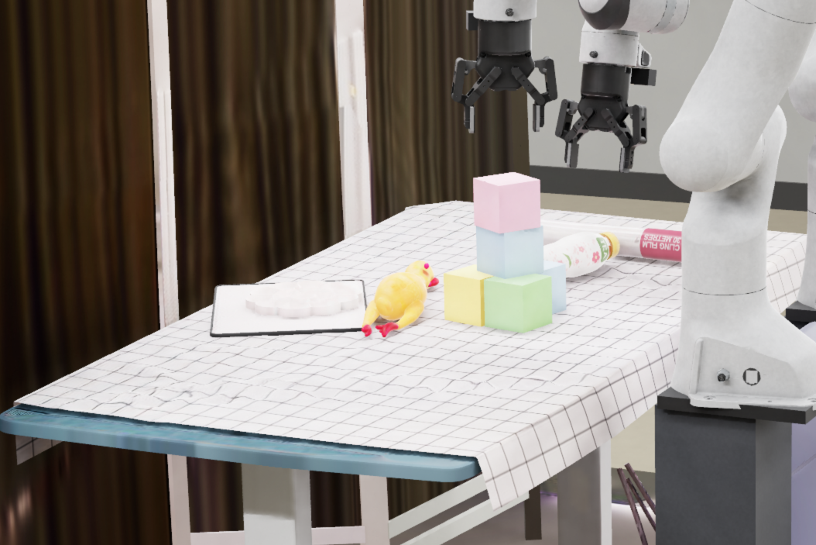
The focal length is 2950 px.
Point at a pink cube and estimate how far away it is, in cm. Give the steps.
Position in the image: (492, 201)
Edges: (473, 203), (540, 201)
Span in the image = √((540 − 473)² + (203 − 201)²) = 67 px
True span ≈ 9.9 cm
Distance = focal length × true span ÷ span in the image = 2950 × 9.9 ÷ 67 = 435.9 cm
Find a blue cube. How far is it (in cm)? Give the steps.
Position in the image: (503, 256)
Edges: (476, 252), (543, 251)
Span in the image = √((543 − 476)² + (252 − 251)²) = 67 px
True span ≈ 9.8 cm
Distance = focal length × true span ÷ span in the image = 2950 × 9.8 ÷ 67 = 431.5 cm
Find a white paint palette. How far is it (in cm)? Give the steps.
Position in the image: (334, 294)
Edges: (245, 298), (363, 298)
Span in the image = 363 − 245 = 118 px
True span ≈ 17.8 cm
Distance = focal length × true span ÷ span in the image = 2950 × 17.8 ÷ 118 = 445.0 cm
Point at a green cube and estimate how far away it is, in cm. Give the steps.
Position in the image: (534, 294)
Edges: (484, 304), (551, 303)
Span in the image = √((551 − 484)² + (304 − 303)²) = 67 px
True span ≈ 9.8 cm
Distance = focal length × true span ÷ span in the image = 2950 × 9.8 ÷ 67 = 431.5 cm
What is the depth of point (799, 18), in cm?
369.3
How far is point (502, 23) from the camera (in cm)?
409.2
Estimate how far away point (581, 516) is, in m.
4.944
